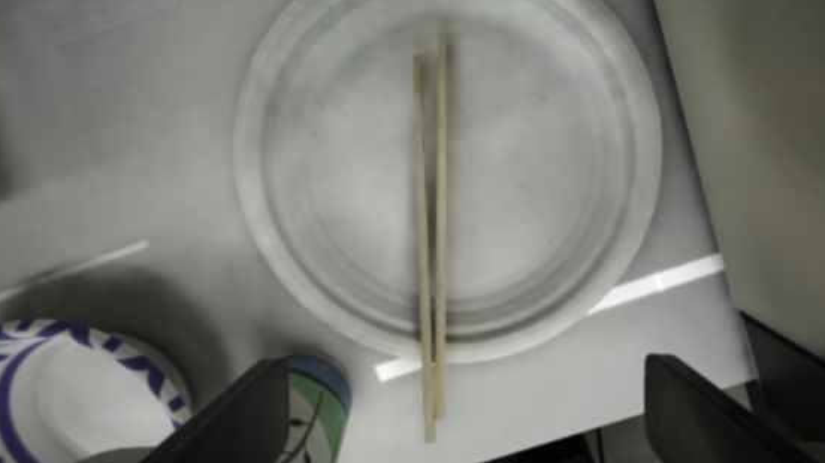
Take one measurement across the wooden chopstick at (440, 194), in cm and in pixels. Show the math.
Physical size: about 21.1 cm
Opposite edges: (439, 420), (441, 37)
Apparent size = sqrt((441 - 439)^2 + (420 - 37)^2) = 383 px
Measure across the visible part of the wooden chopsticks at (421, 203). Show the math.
Physical size: about 21.4 cm
Opposite edges: (417, 55), (429, 443)
Apparent size = sqrt((429 - 417)^2 + (443 - 55)^2) = 388 px
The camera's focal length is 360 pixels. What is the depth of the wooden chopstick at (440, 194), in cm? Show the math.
Depth = focal length * physical size / apparent size = 360 * 21.1 / 383 = 19.8 cm
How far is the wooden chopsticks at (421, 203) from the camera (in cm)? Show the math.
Depth = focal length * physical size / apparent size = 360 * 21.4 / 388 = 19.9 cm
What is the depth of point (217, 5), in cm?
19.9
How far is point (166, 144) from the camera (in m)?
0.211
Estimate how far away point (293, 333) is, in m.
0.229
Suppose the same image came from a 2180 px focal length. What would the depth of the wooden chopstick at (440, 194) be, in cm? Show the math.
Depth = focal length * physical size / apparent size = 2180 * 21.1 / 383 = 120.1 cm
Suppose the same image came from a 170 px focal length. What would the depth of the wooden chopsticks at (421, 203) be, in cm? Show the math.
Depth = focal length * physical size / apparent size = 170 * 21.4 / 388 = 9.4 cm
